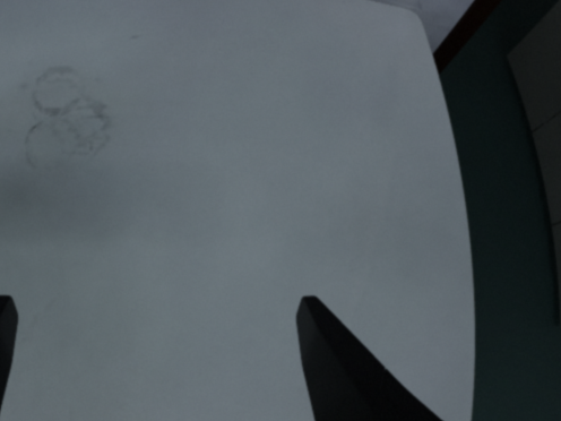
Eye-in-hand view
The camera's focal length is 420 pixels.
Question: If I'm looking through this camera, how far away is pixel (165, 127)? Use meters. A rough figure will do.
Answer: Pixel (165, 127) sits about 0.43 m away.

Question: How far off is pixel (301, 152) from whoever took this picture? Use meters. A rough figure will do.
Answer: Roughly 0.46 m.

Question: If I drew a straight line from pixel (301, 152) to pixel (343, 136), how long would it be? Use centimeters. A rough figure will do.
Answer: Just about 6 cm.

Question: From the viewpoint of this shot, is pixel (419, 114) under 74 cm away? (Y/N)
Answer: Y

